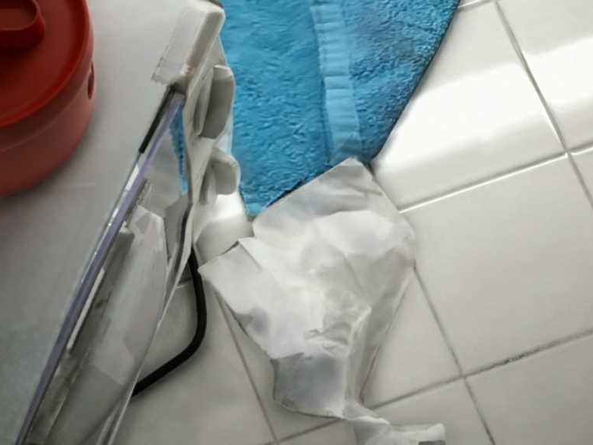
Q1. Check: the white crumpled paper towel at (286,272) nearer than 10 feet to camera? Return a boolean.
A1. true

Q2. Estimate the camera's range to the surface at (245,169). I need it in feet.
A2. 5.3 feet

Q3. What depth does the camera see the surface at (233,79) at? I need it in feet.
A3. 4.9 feet

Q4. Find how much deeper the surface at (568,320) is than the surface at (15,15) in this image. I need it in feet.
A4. 0.7 feet

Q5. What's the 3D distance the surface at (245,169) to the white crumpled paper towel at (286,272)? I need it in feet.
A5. 0.3 feet

